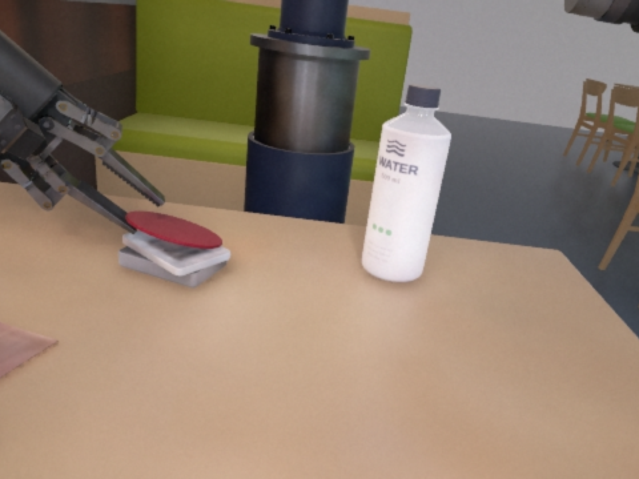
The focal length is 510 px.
What's the depth of the red round coaster at pixel x=204, y=240 in this frame, in cm? No need to be exact. Don't use digits.
Answer:
forty-nine centimetres
what depth is the white water bottle at pixel x=417, y=189 at
Report lengths in cm. No need to be exact. Don't use digits.
Answer:
forty-eight centimetres
What is the depth value of the small gray box at pixel x=145, y=265, in cm? No need to be exact. Don't use digits.
Answer:
forty-eight centimetres
